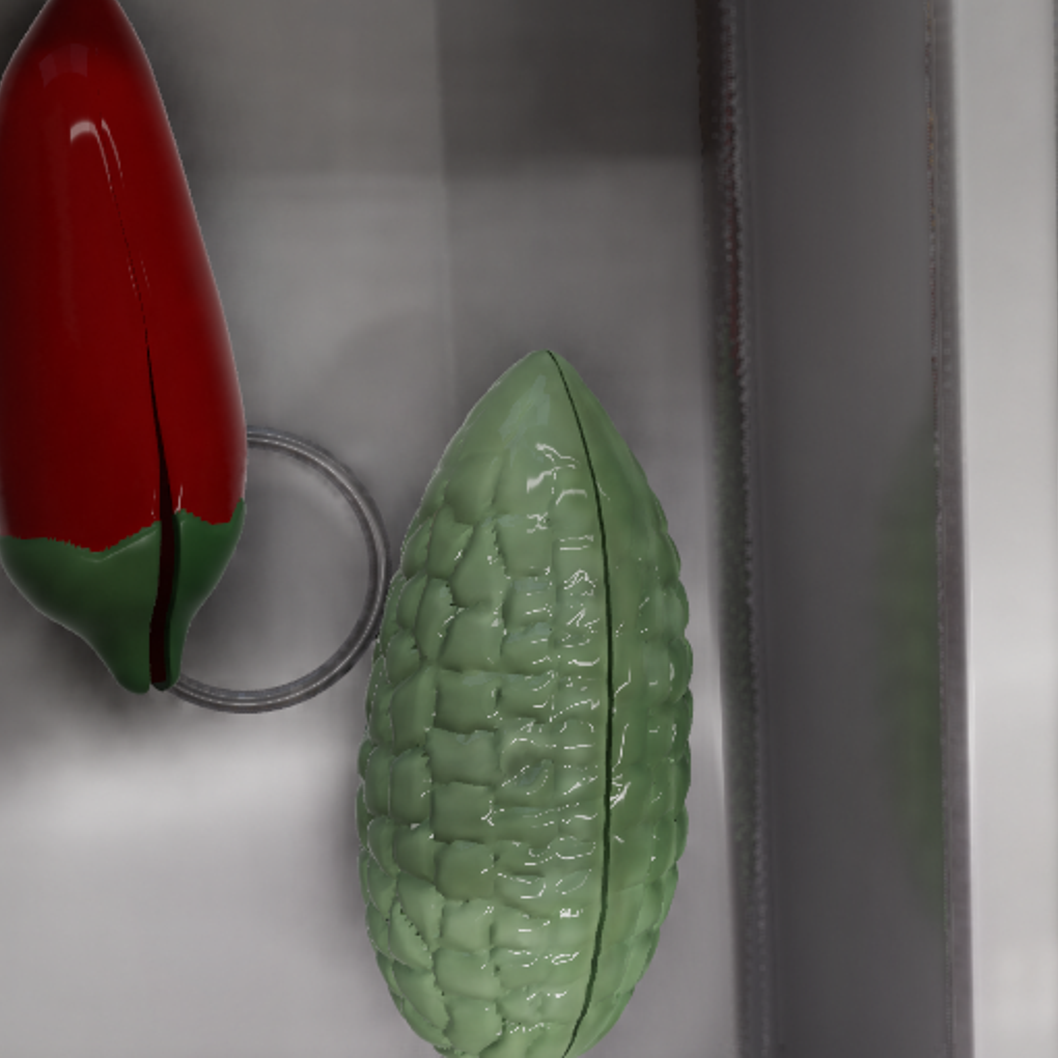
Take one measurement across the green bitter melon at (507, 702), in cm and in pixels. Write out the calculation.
Real span ~ 4.1 cm
Opposite edges: (365, 698), (692, 709)
Apparent span = sqrt((692 - 365)**2 + (709 - 698)**2) = 327 px
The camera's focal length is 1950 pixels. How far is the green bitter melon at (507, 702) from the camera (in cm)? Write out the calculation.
Depth = focal length * real span / apparent span = 1950 * 4.1 / 327 = 24.4 cm
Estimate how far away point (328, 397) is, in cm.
26.7
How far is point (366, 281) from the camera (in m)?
0.27
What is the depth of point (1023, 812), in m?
0.21
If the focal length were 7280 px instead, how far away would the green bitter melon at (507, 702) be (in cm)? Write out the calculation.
Depth = focal length * real span / apparent span = 7280 * 4.1 / 327 = 91.3 cm
